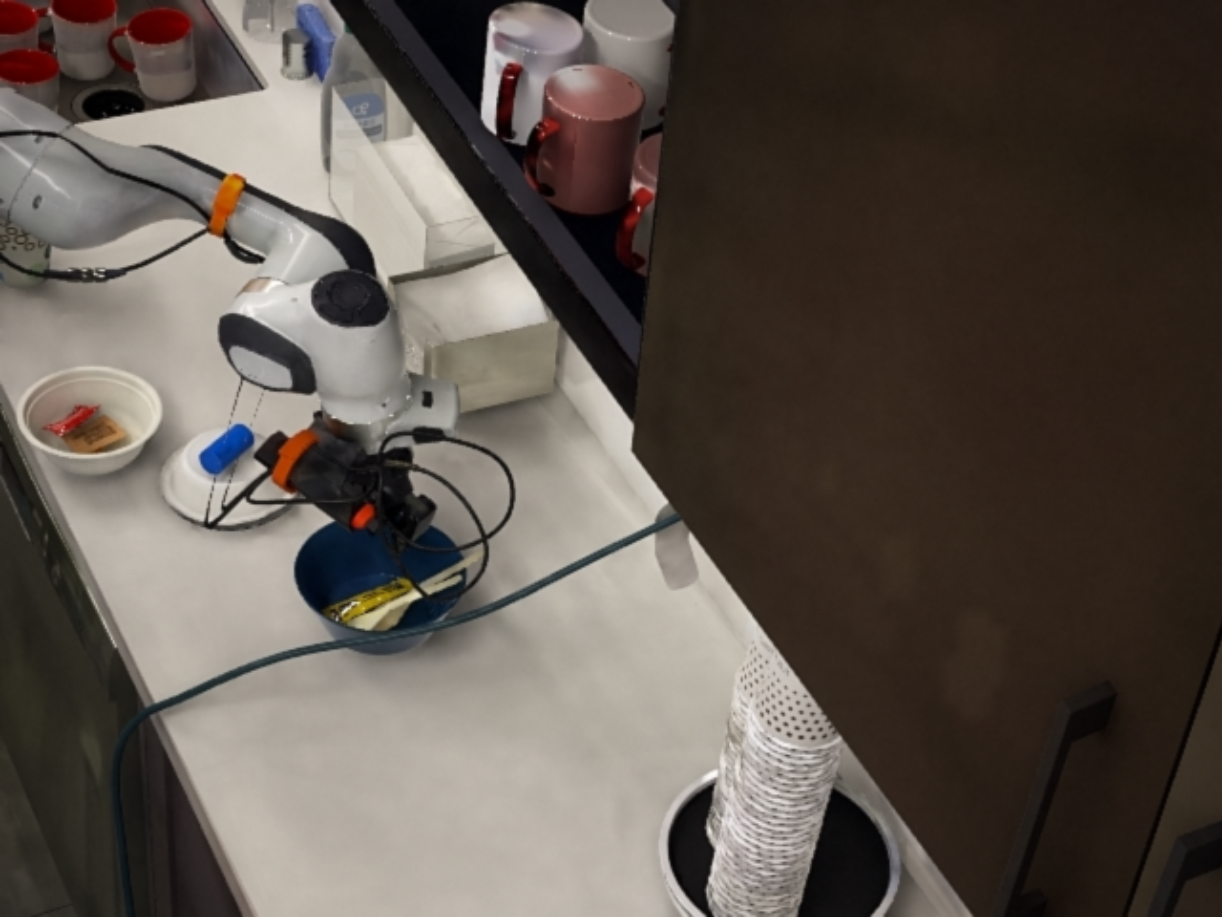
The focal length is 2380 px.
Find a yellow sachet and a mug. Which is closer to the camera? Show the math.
Yellow sachet: pixel (348, 612), depth ≈ 246.1 cm
Mug: pixel (569, 176), depth ≈ 192.2 cm
Compare the depths: 192.2 < 246.1
Answer: mug
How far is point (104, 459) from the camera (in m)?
2.551
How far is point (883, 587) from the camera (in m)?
1.516
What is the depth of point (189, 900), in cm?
258.5
